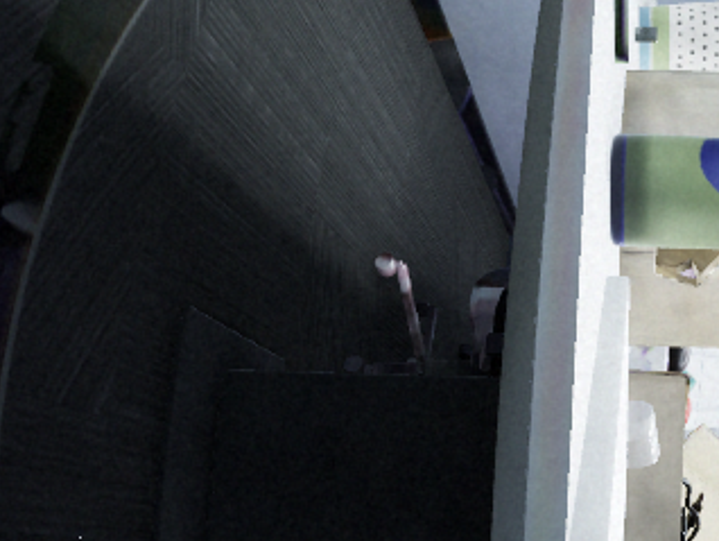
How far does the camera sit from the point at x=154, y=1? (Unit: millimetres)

approximately 1234 mm

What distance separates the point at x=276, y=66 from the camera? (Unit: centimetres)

approximately 166.2 cm

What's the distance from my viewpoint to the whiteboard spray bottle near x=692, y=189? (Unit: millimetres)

approximately 288 mm

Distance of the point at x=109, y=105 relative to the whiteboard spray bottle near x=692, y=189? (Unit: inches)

approximately 40.8 in

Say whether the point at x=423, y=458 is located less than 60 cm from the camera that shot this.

nope

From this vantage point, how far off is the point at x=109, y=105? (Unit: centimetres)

approximately 114.8 cm

